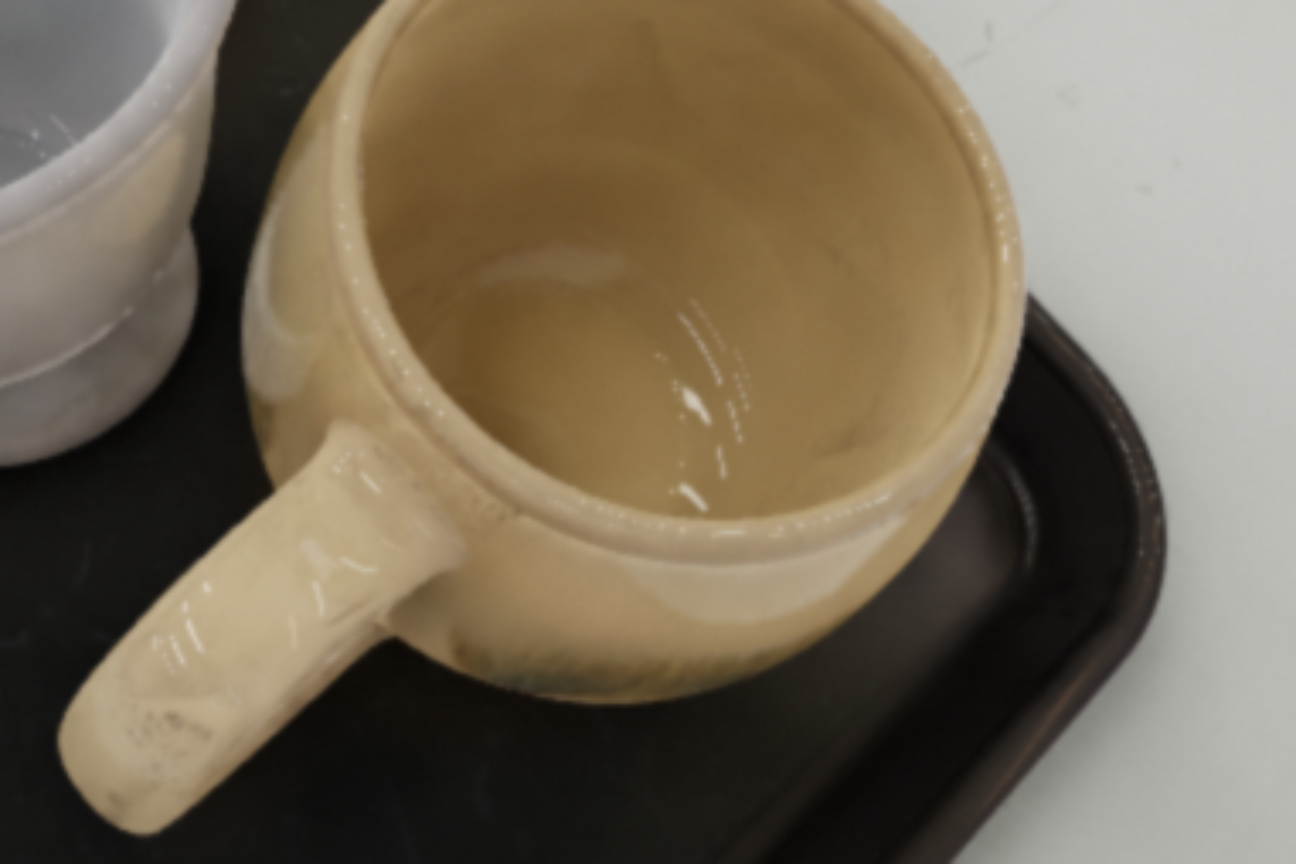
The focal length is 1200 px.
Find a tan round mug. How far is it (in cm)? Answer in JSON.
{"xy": [719, 267], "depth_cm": 21.9}
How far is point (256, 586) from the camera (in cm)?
11.9
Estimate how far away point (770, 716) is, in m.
0.204
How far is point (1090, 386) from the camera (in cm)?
21.8
